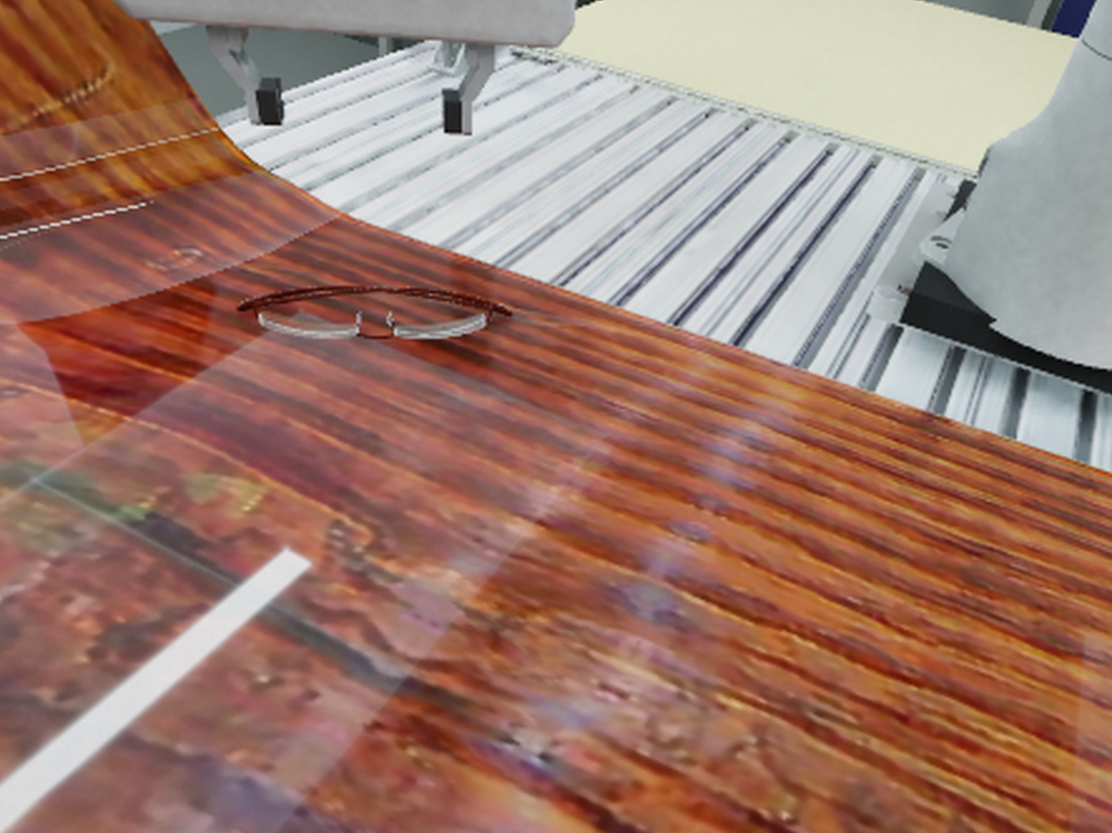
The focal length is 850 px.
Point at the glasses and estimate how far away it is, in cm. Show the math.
Pixel: (257, 302)
Endpoints: (254, 312), (514, 312)
Size in pixels = 514 - 254 = 260 px
Actual size ≈ 13.9 cm
Distance from the camera = focal length · actual size / size in pixels = 850 · 13.9 / 260 = 45.4 cm
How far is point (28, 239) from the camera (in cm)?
47.8
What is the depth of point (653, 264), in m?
0.587
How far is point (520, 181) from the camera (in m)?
0.633
